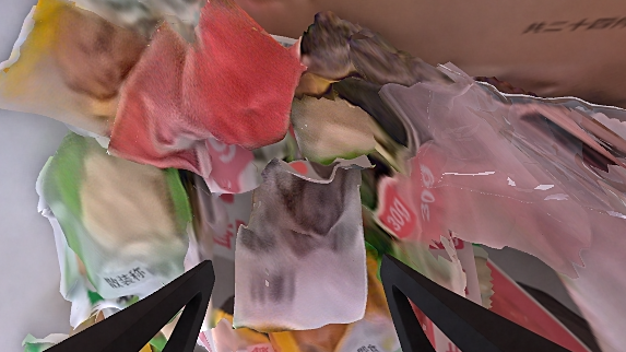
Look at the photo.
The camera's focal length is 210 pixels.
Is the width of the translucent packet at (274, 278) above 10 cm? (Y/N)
N

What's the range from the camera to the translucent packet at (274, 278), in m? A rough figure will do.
0.12 m

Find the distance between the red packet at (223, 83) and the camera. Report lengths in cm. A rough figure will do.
12 cm

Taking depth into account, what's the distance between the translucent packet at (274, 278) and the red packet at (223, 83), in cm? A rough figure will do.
12 cm

